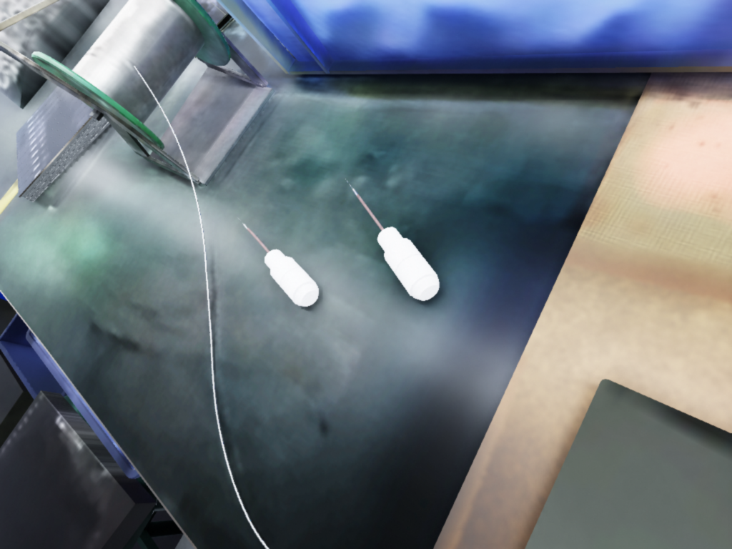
[request] Please compare the white plug at (427, 287) and the spot at pixel (266, 99) and say which is nearer to the camera. Answer in JSON.
[reply] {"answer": "white plug at (427, 287)"}
[request] If you stretched a string from the spot at pixel (266, 99) straight to the white plug at (427, 287), how long would it be (inches)? No need to be exact. Answer in JSON.
[reply] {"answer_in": 7}
[request] Give the depth of the solder spool at (140, 44) relative to the camera. I need it in inches. No need to be exact. Answer in JSON.
[reply] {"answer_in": 9}
